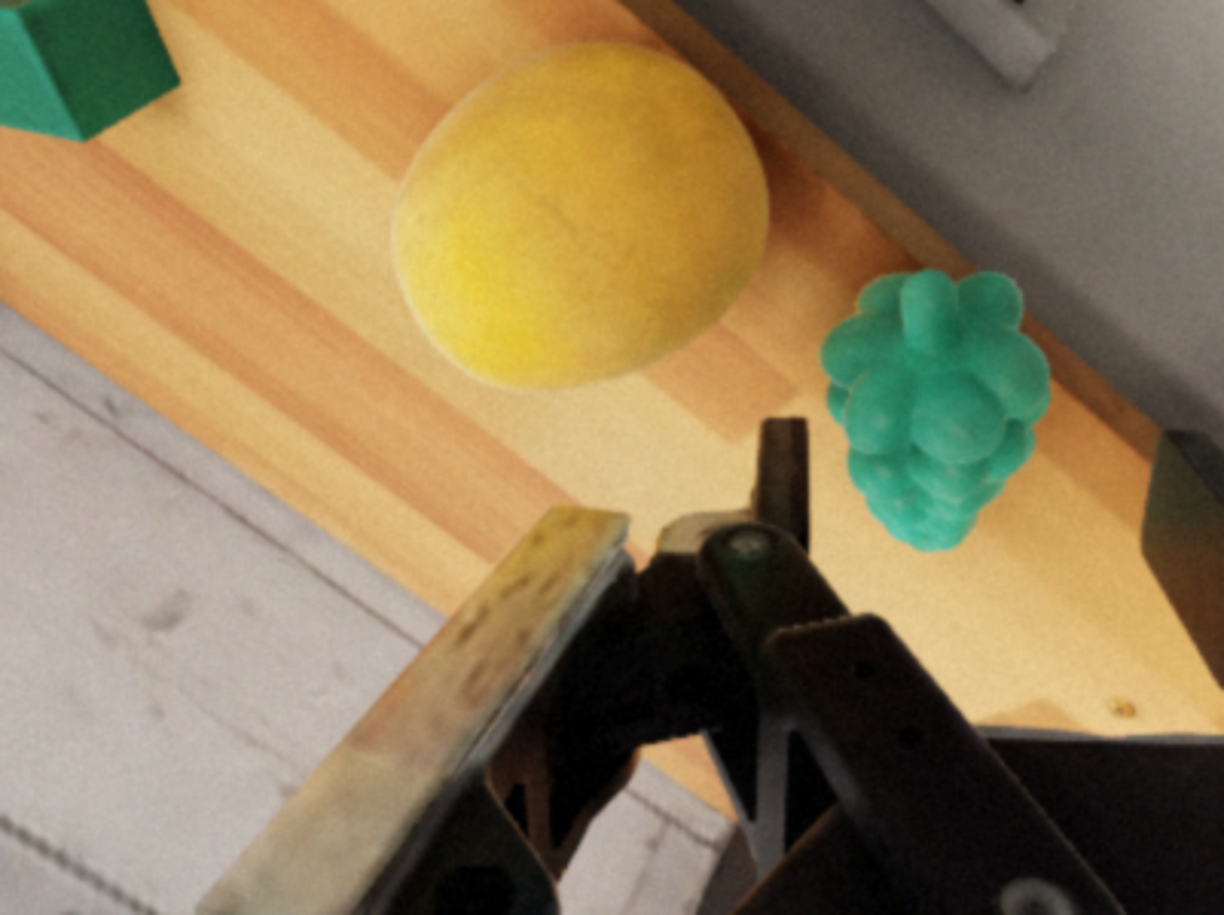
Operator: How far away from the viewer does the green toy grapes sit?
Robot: 179 mm
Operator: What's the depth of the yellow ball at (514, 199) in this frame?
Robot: 159 mm
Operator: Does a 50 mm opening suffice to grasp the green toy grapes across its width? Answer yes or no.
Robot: yes
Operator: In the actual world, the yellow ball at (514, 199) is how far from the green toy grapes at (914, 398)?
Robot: 72 mm
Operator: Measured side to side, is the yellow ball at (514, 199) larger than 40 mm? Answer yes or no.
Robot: yes
